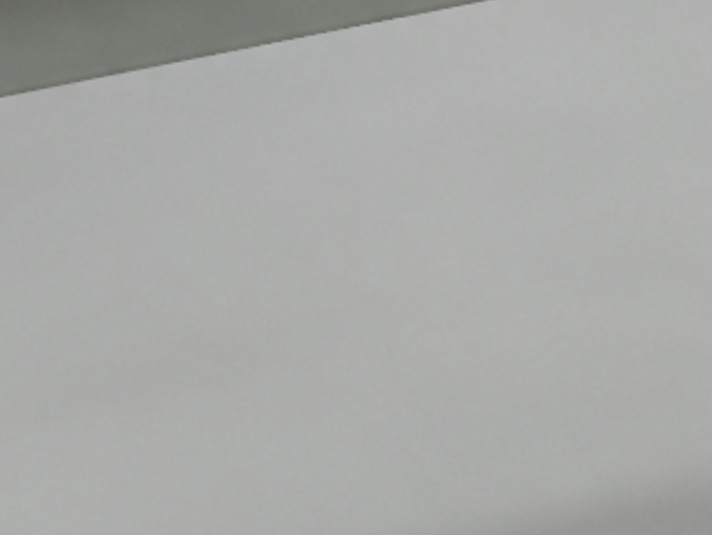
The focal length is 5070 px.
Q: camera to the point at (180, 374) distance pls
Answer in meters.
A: It's about 1.46 m away.
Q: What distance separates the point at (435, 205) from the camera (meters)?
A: 1.56 m.
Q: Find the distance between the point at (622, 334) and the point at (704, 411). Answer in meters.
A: About 0.06 m.
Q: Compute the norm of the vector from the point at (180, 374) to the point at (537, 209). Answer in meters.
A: I get 0.15 m.
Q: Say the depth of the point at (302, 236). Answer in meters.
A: Roughly 1.54 m from the viewpoint.
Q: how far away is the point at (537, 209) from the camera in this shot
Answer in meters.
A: Somewhere near 1.55 m.
